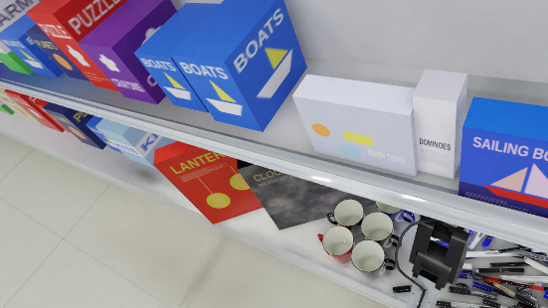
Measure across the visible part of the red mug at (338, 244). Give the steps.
Physical size: about 9.5 cm
Edges: (326, 252), (353, 236)
Size in the image = sqrt((353 - 326)^2 + (252 - 236)^2) = 31 px
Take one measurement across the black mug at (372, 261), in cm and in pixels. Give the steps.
Physical size: about 10.5 cm
Edges: (357, 243), (382, 273)
Size in the image = sqrt((382 - 357)^2 + (273 - 243)^2) = 39 px
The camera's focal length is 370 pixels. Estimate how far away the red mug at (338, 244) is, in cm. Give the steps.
Depth = focal length * physical size / size in the image = 370 * 9.5 / 31 = 113.4 cm
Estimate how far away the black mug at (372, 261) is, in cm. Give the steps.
Depth = focal length * physical size / size in the image = 370 * 10.5 / 39 = 99.6 cm
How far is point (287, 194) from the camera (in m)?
1.102
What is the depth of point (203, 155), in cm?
107.9
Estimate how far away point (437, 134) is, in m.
0.599
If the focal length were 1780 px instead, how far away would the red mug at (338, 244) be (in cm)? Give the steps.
Depth = focal length * physical size / size in the image = 1780 * 9.5 / 31 = 545.5 cm
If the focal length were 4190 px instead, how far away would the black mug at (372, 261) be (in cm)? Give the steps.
Depth = focal length * physical size / size in the image = 4190 * 10.5 / 39 = 1128.1 cm
